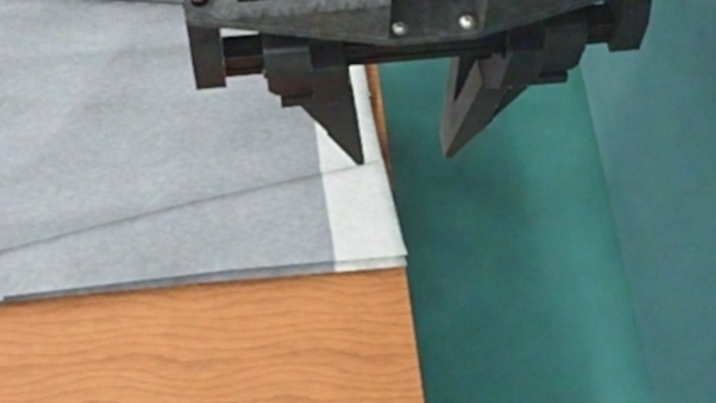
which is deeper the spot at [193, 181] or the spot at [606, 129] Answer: The spot at [606, 129].
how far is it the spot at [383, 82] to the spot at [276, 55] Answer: 0.370 metres.
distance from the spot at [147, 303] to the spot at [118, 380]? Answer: 0.038 metres.
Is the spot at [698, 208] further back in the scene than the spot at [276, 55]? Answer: Yep.
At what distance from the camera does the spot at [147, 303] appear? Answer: 0.420 metres.
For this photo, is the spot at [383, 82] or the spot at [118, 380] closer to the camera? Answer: The spot at [118, 380].
